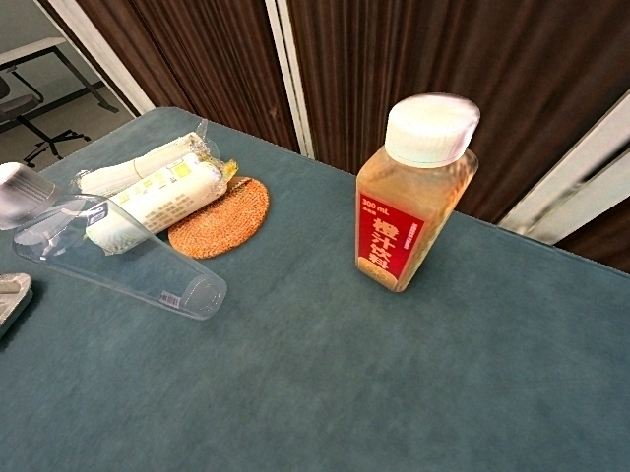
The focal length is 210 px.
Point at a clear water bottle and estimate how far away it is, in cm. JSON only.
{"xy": [94, 231], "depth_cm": 11.8}
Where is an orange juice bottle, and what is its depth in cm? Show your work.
Pixel: (405, 231)
Edge pixels: (357, 176), (442, 227)
Apparent size = sqrt((442 - 357)**2 + (227 - 176)**2) = 99 px
Real size ~ 5.7 cm
Distance = focal length * real size / apparent size = 210 * 5.7 / 99 = 12.1 cm
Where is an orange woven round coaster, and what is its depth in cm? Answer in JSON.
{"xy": [220, 228], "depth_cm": 28.8}
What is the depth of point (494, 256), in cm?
21.4
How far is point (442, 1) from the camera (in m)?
0.194
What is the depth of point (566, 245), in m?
0.254
